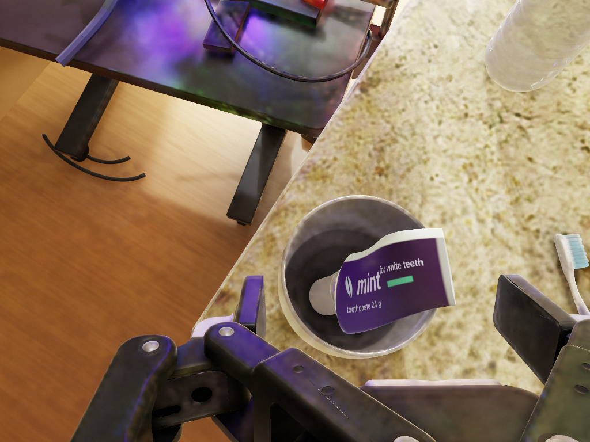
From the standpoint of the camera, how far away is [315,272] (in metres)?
0.309

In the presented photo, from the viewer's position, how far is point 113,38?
0.497m

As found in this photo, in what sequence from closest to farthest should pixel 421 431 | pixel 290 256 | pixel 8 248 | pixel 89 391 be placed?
pixel 421 431, pixel 290 256, pixel 89 391, pixel 8 248

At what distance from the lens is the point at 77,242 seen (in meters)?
1.198

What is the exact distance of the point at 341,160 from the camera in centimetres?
33.6

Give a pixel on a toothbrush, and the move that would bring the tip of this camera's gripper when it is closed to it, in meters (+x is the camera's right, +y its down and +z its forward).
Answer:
(568,250), offset (0.166, -0.003, 0.137)

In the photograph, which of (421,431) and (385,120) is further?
(385,120)

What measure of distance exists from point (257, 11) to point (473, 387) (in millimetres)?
509

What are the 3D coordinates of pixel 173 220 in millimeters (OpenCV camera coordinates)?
(-347, -1, 1212)

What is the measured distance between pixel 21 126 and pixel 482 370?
4.693ft

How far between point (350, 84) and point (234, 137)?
0.394 meters

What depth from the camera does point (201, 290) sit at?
1164mm

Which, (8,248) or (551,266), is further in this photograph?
(8,248)

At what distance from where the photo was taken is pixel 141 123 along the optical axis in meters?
1.287

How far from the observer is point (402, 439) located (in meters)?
0.069

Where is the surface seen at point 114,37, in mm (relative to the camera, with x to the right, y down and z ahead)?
(-210, -214, 497)

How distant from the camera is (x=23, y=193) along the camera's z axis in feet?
4.049

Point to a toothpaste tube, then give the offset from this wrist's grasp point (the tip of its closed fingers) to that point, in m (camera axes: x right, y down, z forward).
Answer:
(386, 295), offset (0.015, 0.013, 0.044)

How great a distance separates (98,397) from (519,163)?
339mm
